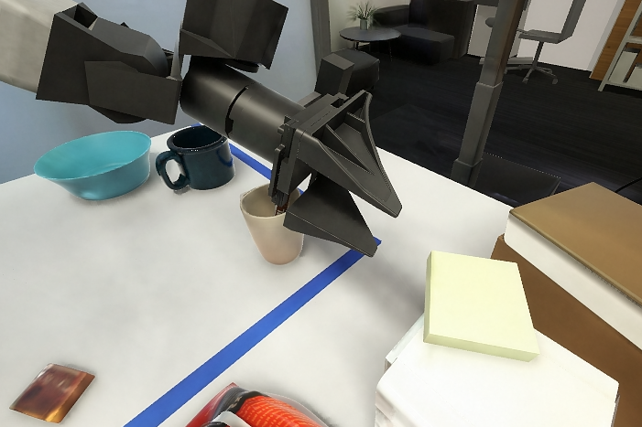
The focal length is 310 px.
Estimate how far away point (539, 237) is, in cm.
29.8
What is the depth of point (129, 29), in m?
0.242
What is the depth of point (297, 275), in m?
0.435
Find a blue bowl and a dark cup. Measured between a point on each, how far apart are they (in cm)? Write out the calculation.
Blue bowl: pixel (88, 158), depth ≈ 61.3 cm
Dark cup: pixel (201, 164), depth ≈ 55.1 cm
Gap in the image plane ≈ 25.9 cm
Depth gap = 61.3 − 55.1 = 6.2 cm
Distance = √(gap in the image plane² + depth gap²) = √(25.9² + 6.2²) = 26.6 cm
